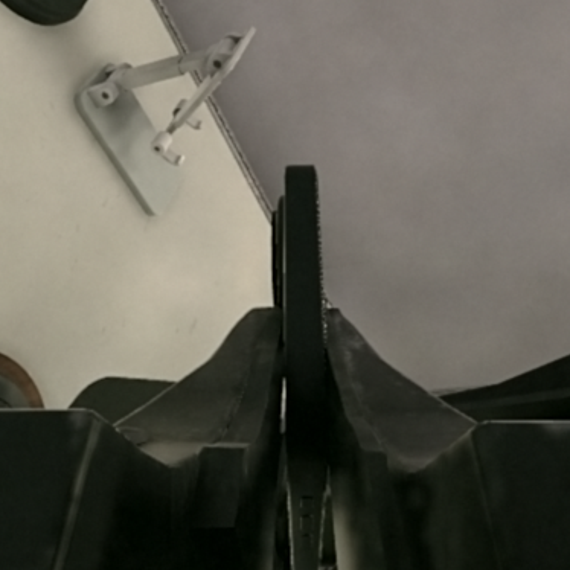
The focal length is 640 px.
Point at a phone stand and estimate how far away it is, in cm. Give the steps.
Pixel: (108, 96)
Endpoints: (97, 69), (204, 123)
Span in pixels = √((204 - 97)² + (123 - 69)²) = 120 px
Physical span ≈ 9.0 cm
Depth = focal length · physical span / span in pixels = 640 · 9.0 / 120 = 48.0 cm
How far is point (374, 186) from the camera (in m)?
0.709
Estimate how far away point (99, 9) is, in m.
0.506
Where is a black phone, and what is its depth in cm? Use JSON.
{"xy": [294, 212], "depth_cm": 13.7}
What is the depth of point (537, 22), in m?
0.559
